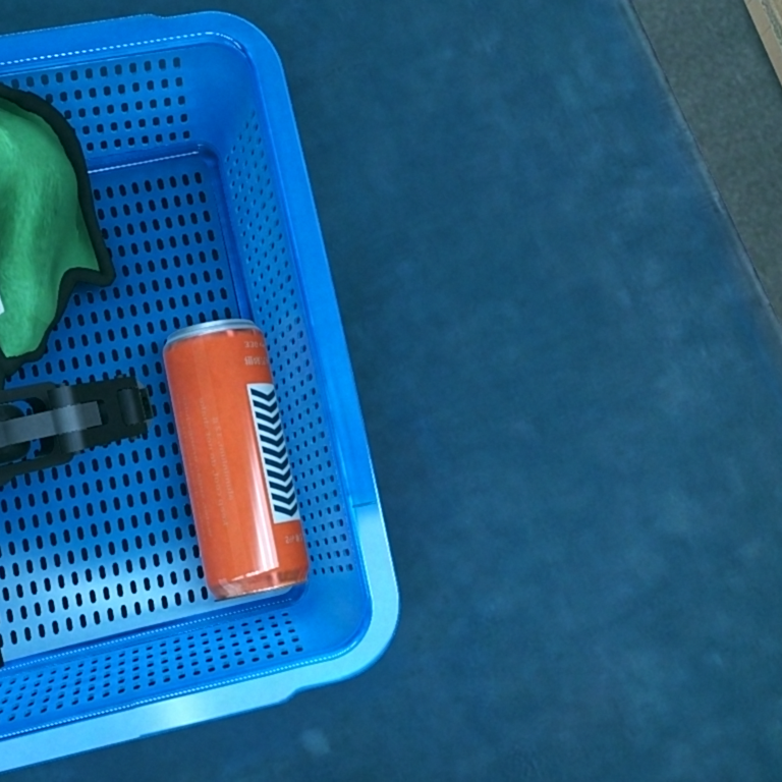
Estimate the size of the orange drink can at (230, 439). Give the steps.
Physical span ≈ 14.7 cm
Opposite edges: (207, 321), (261, 592)
Span in the image = √((261 − 207)² + (592 − 321)²) = 276 px
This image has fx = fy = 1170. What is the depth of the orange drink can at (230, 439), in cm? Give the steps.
Depth = focal length × physical span ÷ span in the image = 1170 × 14.7 ÷ 276 = 62.3 cm
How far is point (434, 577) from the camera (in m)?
0.687
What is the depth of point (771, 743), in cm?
70.1
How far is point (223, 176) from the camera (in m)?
0.695
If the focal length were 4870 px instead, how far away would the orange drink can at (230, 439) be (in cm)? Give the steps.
Depth = focal length × physical span ÷ span in the image = 4870 × 14.7 ÷ 276 = 259.4 cm
